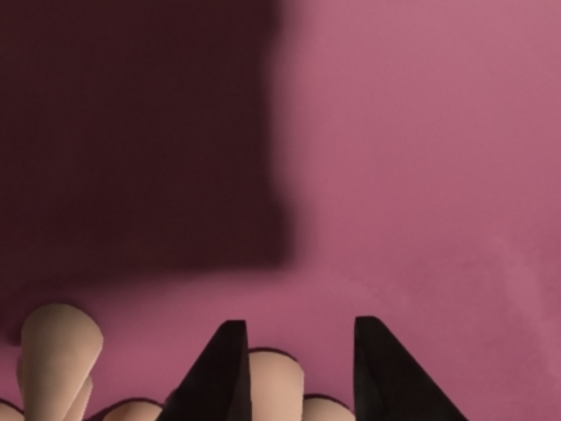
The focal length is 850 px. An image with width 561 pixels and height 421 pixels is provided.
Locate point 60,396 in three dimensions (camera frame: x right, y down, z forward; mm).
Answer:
(-48, 41, 182)

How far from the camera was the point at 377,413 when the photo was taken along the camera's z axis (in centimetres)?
8.9

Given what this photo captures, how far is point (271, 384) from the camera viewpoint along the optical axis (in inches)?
7.85

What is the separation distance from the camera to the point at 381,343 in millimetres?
100

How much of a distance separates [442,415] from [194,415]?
0.94 inches

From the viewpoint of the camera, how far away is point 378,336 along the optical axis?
0.336 ft

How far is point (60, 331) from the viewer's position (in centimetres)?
19.2

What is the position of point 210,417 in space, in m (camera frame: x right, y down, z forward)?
(-0.007, 0.020, 0.082)

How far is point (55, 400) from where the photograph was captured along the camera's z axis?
18.1cm

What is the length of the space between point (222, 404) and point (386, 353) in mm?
22

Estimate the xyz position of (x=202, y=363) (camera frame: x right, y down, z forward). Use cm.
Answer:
(-0.9, 1.7, 9.6)

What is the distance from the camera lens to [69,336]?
19.2cm

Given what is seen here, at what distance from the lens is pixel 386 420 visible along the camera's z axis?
0.083 m

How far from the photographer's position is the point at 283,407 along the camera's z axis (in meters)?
0.196
